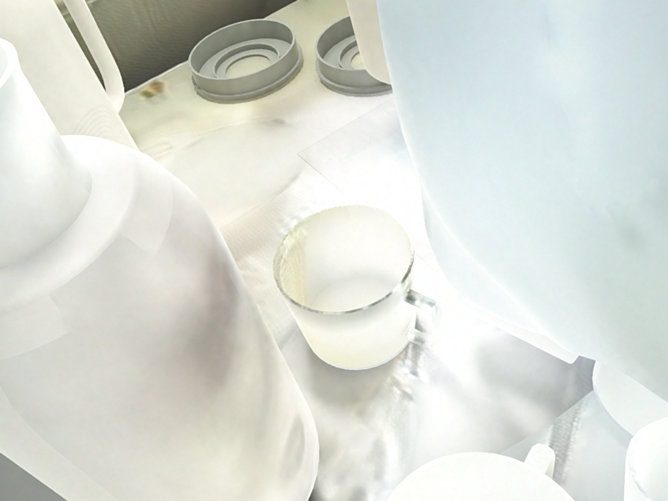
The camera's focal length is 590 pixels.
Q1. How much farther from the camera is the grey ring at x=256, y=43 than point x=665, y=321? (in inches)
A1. Roughly 22.5 inches.

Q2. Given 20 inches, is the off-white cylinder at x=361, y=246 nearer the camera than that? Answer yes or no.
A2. Yes

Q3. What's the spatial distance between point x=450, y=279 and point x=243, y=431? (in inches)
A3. Around 4.8 inches.

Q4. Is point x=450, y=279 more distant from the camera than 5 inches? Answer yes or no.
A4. Yes

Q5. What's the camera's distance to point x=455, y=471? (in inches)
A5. Its depth is about 10.9 inches.

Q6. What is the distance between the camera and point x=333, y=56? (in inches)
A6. Approximately 26.4 inches.

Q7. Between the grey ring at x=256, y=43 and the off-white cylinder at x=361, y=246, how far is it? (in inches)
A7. Approximately 15.3 inches.

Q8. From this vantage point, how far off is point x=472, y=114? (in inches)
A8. Roughly 7.1 inches.

